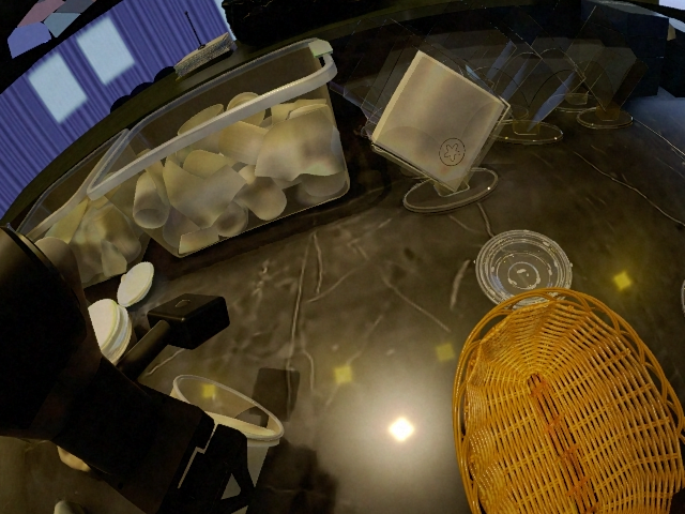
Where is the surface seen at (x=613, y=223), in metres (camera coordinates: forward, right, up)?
(0.264, 0.292, 0.036)

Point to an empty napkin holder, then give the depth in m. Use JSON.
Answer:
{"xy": [598, 56], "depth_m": 0.313}

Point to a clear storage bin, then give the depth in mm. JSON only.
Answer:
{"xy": [239, 187], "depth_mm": 364}

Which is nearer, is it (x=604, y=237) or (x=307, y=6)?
(x=604, y=237)

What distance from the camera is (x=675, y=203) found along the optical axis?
242 millimetres

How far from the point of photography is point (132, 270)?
0.441m

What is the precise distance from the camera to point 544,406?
0.625 feet

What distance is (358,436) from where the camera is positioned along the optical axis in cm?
22.9

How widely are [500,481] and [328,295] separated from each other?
229 mm

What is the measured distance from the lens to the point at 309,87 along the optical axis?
0.273 m

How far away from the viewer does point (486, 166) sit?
1.220 ft

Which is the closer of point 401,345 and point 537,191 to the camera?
point 401,345

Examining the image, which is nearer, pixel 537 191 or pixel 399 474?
pixel 399 474

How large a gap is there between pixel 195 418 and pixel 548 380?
239mm

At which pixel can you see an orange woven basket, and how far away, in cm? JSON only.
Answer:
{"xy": [483, 451], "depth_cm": 17.3}

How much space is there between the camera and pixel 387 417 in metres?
0.232

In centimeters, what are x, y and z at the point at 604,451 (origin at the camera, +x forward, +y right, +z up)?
(15.0, 18.8, -14.0)

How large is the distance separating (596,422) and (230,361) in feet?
1.095

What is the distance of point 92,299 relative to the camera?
466mm

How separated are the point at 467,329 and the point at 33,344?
0.279m
